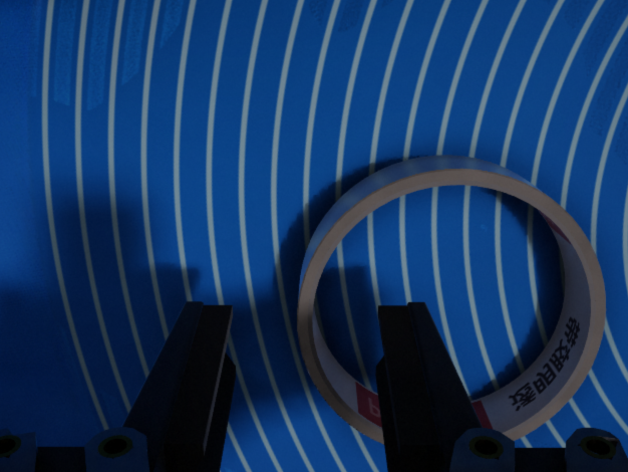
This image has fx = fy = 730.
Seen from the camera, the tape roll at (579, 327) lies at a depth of 209 mm.
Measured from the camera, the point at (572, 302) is 216 mm away.
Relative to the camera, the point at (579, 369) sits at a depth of 205 mm.
